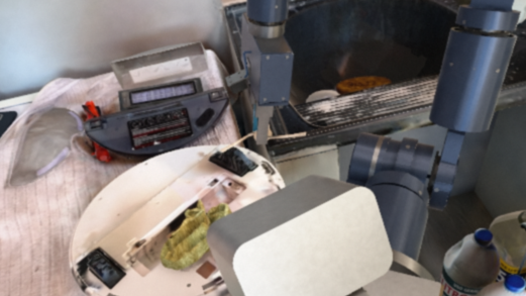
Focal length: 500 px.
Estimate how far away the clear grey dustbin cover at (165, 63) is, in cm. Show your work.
True size ~ 21.0 cm
Endpoints: (116, 76), (206, 53)
Size in the image = sqrt((206 - 116)**2 + (76 - 53)**2) = 93 px
Depth = focal length * true size / size in the image = 500 * 21.0 / 93 = 112.9 cm
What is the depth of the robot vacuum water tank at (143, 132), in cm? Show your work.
True size ~ 26.0 cm
Endpoints: (97, 144), (224, 113)
Size in the image = sqrt((224 - 97)**2 + (144 - 113)**2) = 131 px
Depth = focal length * true size / size in the image = 500 * 26.0 / 131 = 99.2 cm
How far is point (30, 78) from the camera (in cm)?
126.9
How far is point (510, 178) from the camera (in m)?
1.69
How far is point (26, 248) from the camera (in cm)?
88.4
